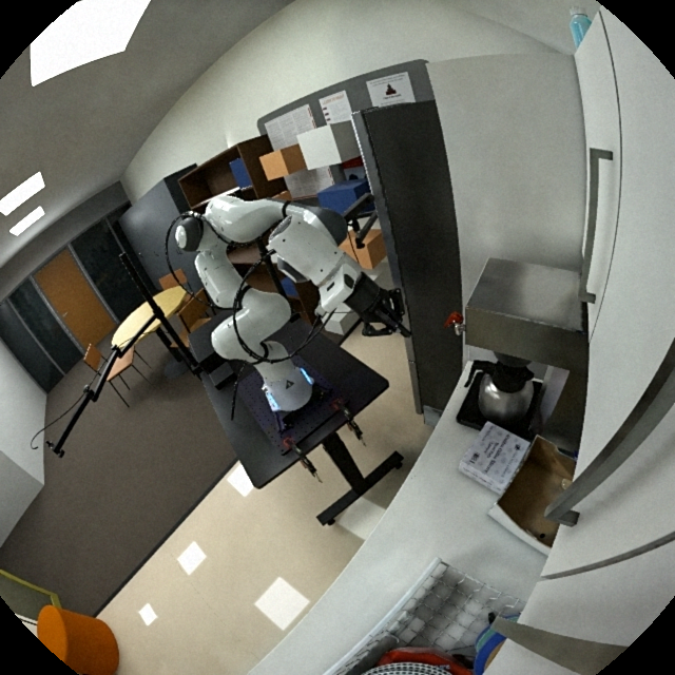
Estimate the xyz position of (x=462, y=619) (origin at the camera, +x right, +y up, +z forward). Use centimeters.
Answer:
(28.2, -63.8, 39.7)

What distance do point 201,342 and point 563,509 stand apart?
157.0 centimetres

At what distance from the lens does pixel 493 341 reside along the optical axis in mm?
544

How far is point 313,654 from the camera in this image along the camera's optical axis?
403mm

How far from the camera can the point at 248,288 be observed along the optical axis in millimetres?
811

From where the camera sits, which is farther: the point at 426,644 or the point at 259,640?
the point at 259,640

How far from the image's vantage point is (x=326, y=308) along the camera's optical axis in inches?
20.56

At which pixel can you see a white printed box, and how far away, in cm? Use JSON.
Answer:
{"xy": [492, 455], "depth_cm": 64.0}

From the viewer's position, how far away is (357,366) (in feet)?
3.690

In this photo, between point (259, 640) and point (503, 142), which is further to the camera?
point (259, 640)

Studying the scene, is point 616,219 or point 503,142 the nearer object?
point 616,219

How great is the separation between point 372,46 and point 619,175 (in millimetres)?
1721

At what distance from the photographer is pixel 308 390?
100.8 cm

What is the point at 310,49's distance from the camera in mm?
1231

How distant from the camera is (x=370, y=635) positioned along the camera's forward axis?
0.352 meters

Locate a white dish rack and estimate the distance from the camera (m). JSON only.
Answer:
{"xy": [363, 644], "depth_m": 0.338}

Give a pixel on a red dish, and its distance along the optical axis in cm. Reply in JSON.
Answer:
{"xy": [407, 653], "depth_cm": 33.0}

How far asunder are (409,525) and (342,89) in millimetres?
2161

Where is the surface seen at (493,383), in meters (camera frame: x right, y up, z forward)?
(0.430, -0.127, 0.726)

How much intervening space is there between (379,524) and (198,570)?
1551mm
